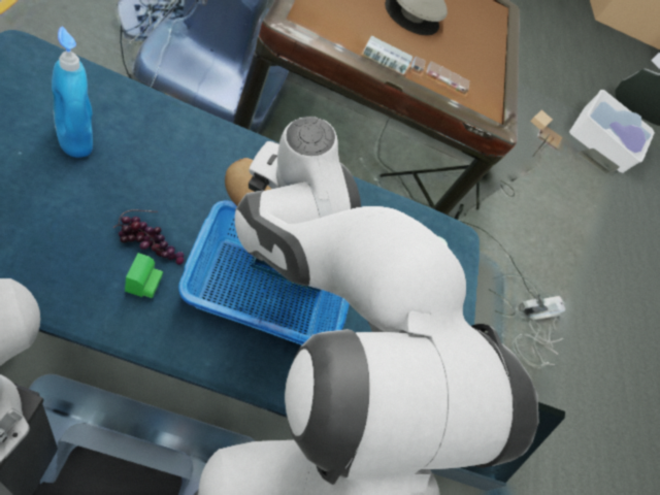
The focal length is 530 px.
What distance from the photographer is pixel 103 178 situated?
48.43 inches

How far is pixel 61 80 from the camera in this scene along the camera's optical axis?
1086 mm

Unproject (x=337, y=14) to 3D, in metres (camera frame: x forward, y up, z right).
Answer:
(1.904, 0.838, 0.028)

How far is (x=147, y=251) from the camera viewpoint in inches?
46.25

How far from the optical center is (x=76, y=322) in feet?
3.426

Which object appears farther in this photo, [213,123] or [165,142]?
[213,123]

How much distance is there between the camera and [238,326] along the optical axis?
3.794 ft

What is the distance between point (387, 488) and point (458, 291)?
0.568ft

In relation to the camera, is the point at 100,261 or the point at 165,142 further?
the point at 165,142

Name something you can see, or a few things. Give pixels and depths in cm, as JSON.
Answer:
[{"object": "blue detergent bottle", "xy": [73, 125], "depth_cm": 114.1}, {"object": "blue basket", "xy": [210, 236], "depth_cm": 116.4}, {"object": "green block", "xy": [149, 276], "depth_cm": 110.3}, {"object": "grapes", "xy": [167, 251], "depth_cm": 116.6}]

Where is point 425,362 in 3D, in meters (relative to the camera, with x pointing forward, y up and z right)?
(0.411, -0.090, 0.074)

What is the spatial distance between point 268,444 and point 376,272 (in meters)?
0.318

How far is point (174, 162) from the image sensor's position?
132.4cm

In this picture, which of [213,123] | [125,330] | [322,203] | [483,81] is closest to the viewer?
[322,203]

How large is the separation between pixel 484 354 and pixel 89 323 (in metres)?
0.863

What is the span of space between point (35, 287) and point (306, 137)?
68.0 centimetres

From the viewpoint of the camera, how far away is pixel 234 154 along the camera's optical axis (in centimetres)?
140.4

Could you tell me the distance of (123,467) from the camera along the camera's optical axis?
152.4 centimetres
